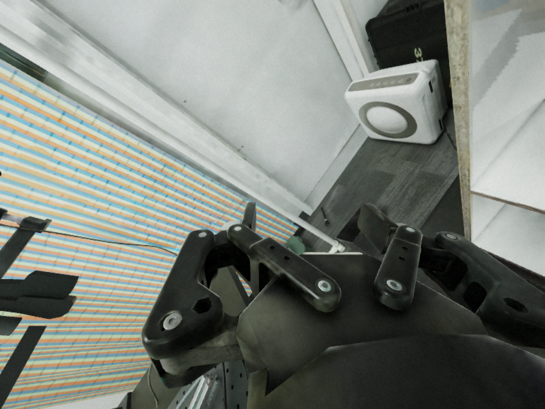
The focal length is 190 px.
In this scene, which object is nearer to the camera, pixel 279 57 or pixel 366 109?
pixel 279 57

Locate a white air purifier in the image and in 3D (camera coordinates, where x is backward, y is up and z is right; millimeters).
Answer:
[395,111], at (-988, 491, 648)

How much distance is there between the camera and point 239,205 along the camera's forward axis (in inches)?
41.14

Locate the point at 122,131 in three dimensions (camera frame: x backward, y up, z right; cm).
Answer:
(-68.1, 26.4, -54.4)

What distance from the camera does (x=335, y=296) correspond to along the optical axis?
0.063 m

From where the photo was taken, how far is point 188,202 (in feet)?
2.958

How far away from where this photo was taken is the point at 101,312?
912mm

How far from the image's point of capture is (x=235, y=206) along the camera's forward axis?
1.036 meters

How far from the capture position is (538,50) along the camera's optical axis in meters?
0.202

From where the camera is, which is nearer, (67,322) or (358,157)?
(67,322)

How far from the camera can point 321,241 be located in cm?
133.1

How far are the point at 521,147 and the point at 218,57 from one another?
1.082 m

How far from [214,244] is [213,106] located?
1.061 m

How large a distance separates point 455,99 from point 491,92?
4.7 cm

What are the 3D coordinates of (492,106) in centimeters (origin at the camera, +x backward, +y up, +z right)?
(-20.6, 10.7, 24.1)

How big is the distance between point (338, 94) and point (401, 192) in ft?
2.586

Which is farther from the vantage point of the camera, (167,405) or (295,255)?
(167,405)

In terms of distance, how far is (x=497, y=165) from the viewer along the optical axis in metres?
0.281
